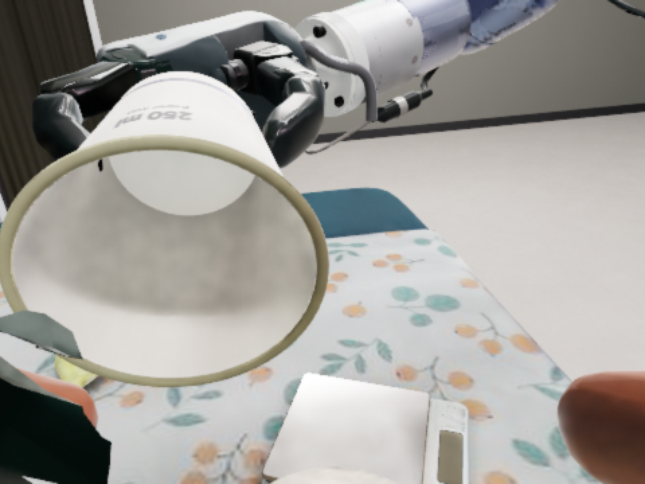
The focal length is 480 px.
Is the white paper cup located at column 183, row 186 in front of point column 484, row 375, as seen from the camera? (yes/no)
Answer: Yes
Point column 266, row 369 is how far from the camera? A rough figure will do.
Answer: ~16 inches
Does point column 114, row 84 lie beyond 10 inches of the camera? (yes/no)
Answer: No
depth check: point column 270, row 320 beyond point column 417, row 313? (yes/no)
Answer: No
Need the farther of point column 235, row 211 and point column 225, row 22 from the camera.
Answer: Point column 225, row 22
